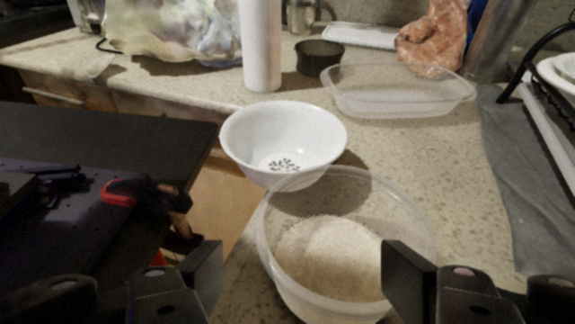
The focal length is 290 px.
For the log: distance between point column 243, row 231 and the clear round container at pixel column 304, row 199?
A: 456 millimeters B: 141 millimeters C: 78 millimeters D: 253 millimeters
C: 78 millimeters
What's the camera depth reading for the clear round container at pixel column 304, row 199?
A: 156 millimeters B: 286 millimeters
B: 286 millimeters
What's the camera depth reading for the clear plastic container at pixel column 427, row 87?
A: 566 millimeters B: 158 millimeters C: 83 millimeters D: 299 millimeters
A: 566 millimeters
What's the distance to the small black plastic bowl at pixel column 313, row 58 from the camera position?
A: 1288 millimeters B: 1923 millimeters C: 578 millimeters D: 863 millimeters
C: 578 millimeters
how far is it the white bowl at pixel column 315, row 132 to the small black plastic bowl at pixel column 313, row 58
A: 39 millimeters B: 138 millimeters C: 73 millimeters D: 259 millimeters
D: 259 millimeters
